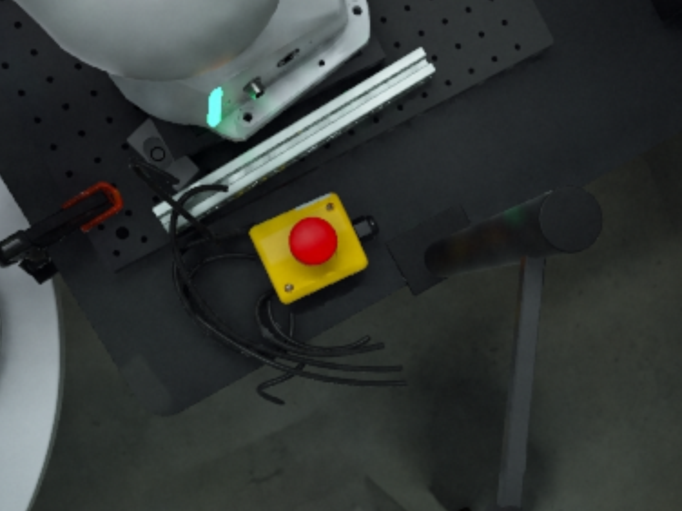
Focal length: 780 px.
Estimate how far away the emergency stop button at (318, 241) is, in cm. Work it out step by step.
True size ≈ 3.8 cm
Edge pixels: (288, 241), (337, 241)
Size in pixels = 337 - 288 = 49 px
Depth = focal length · true size / size in pixels = 780 · 3.8 / 49 = 60.5 cm
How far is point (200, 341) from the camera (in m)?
0.69
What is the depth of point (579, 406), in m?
1.74
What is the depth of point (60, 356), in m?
0.88
